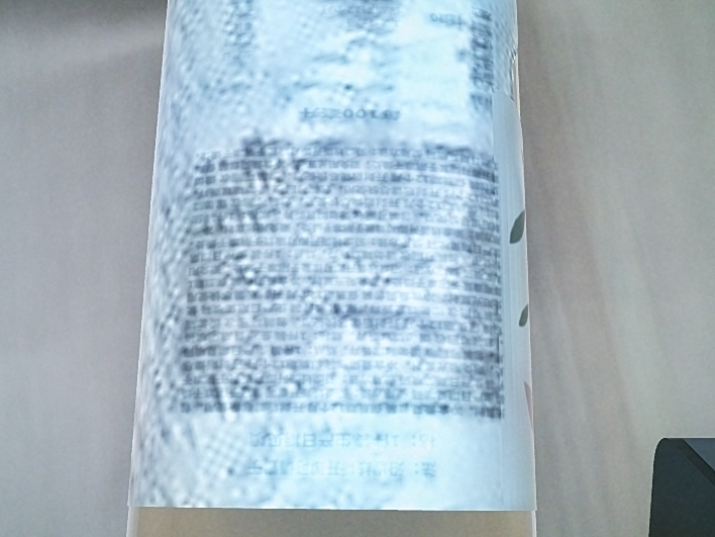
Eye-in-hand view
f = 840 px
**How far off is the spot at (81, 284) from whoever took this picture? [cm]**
18.3 cm.

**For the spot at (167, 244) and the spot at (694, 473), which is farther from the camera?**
The spot at (167, 244).

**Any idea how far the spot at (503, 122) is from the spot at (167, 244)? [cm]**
5.5 cm.

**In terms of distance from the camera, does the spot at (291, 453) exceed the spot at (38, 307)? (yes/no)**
No.

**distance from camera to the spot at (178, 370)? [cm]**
11.7 cm.

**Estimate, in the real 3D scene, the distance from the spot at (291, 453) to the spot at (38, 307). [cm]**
9.4 cm.

